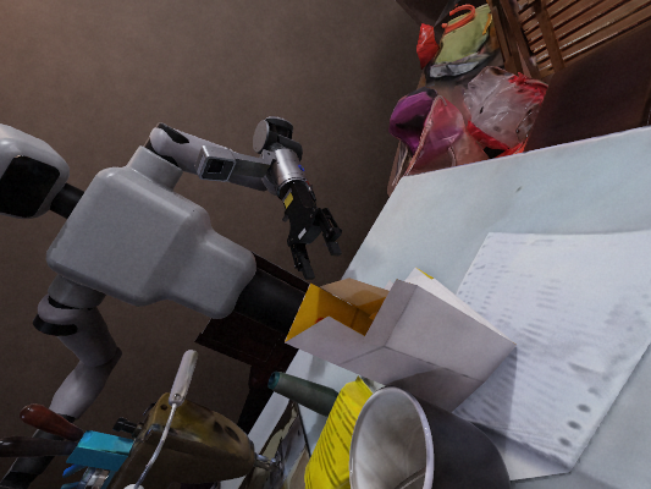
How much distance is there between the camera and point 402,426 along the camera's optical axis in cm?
23.6

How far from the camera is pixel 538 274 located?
0.837 feet

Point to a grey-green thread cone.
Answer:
(302, 390)

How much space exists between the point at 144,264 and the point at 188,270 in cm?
8.5

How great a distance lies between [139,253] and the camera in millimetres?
584

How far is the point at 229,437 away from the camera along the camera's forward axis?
410 millimetres

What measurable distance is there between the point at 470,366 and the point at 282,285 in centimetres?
57.5

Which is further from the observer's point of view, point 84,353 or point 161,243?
point 84,353

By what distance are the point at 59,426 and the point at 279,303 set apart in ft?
1.43

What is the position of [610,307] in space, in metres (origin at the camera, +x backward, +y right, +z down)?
(-0.199, 0.210, 0.046)

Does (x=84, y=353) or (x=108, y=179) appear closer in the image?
(x=108, y=179)

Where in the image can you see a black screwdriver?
(48, 446)

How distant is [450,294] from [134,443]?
44.5 cm

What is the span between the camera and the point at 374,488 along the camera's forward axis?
0.20 m

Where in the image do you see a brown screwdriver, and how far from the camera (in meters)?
(51, 418), 0.326 meters

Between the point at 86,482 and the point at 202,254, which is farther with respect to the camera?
the point at 202,254

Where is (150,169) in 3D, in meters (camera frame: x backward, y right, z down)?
(-0.605, -0.382, -0.164)

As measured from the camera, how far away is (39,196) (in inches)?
21.15

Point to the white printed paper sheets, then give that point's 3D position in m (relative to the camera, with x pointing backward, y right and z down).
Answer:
[591,349], at (-0.195, 0.193, 0.076)

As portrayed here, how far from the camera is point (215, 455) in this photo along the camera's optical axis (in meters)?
0.38

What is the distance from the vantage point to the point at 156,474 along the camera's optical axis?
35.9 cm
